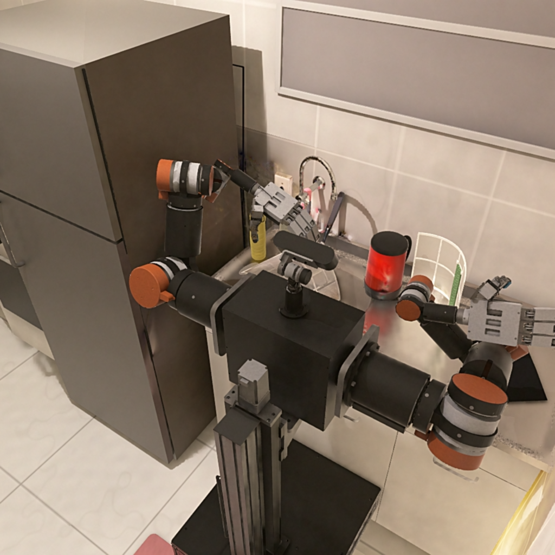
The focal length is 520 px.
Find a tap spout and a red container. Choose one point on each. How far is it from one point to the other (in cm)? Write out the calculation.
Tap spout: pixel (333, 193), depth ≈ 174.3 cm
Red container: pixel (383, 288), depth ≈ 179.0 cm
Offset in the image plane ≈ 36.4 cm
Depth offset = 179.0 - 174.3 = 4.7 cm
Distance = √(offset in the image plane² + depth offset²) = √(36.4² + 4.7²) = 36.7 cm
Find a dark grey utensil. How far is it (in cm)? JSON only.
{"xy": [331, 218], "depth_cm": 196.9}
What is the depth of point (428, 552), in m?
1.955
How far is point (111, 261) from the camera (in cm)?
164.5
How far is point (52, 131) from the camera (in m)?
1.444
